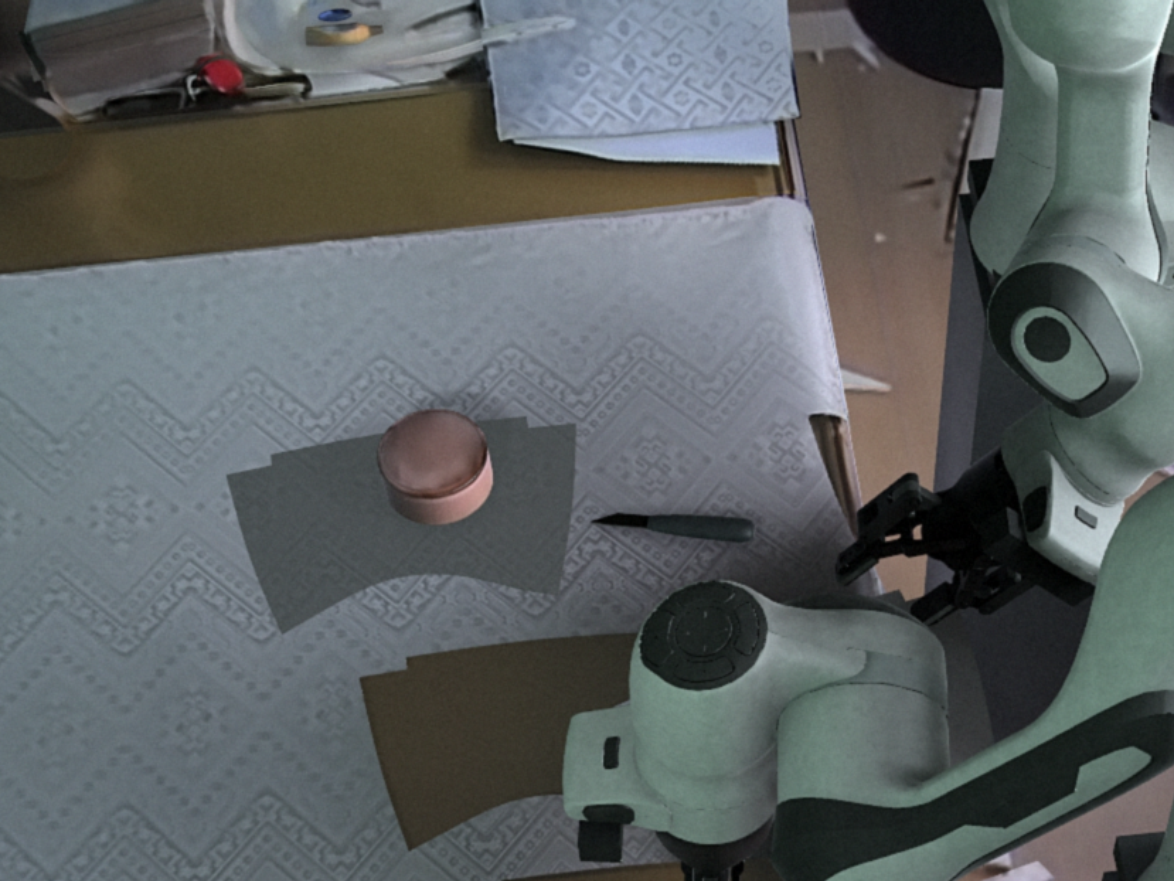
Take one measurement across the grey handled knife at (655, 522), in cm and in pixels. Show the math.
True span ≈ 12.6 cm
Opposite edges: (600, 518), (754, 531)
Span in the image = √((754 − 600)² + (531 − 518)²) = 155 px
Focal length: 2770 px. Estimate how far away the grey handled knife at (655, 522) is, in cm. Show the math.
Distance from the camera = focal length × true span ÷ span in the image = 2770 × 12.6 ÷ 155 = 225.2 cm
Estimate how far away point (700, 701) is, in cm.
150.2
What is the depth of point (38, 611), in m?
2.221
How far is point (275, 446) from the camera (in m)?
2.297
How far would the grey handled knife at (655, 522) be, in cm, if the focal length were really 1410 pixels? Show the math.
Distance from the camera = focal length × true span ÷ span in the image = 1410 × 12.6 ÷ 155 = 114.6 cm
